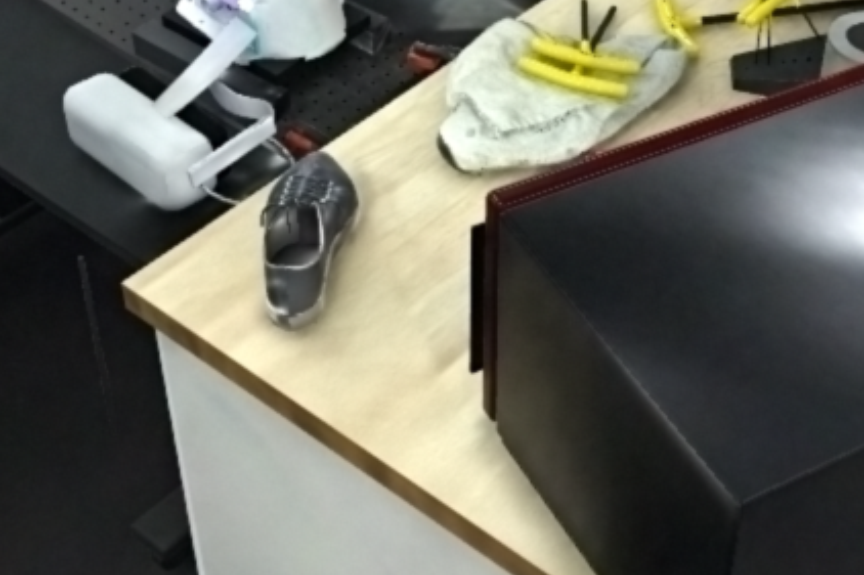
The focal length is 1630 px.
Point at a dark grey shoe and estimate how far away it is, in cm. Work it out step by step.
Location: (295, 215)
Opposite edges: (260, 223), (335, 253)
Size in pixels = sqrt((335 - 260)^2 + (253 - 223)^2) = 81 px
True size ≈ 8.2 cm
Distance = focal length * true size / size in pixels = 1630 * 8.2 / 81 = 165.0 cm
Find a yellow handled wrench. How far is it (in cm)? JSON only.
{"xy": [580, 54], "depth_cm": 186.4}
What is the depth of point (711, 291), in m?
1.237
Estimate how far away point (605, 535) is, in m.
1.309
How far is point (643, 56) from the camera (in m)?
1.905
